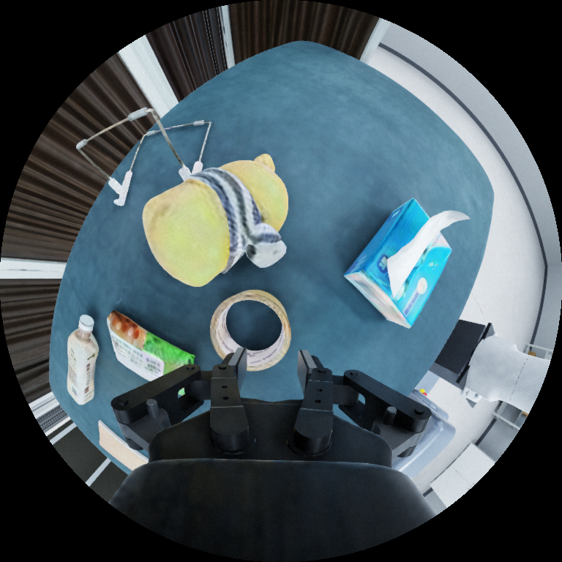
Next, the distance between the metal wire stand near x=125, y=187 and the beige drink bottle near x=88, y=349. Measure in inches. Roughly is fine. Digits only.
12
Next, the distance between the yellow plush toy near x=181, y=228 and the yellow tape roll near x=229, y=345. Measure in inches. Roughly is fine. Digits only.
6
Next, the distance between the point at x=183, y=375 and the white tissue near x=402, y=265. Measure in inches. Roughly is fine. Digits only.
8
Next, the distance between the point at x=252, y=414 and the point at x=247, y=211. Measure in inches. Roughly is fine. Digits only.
6
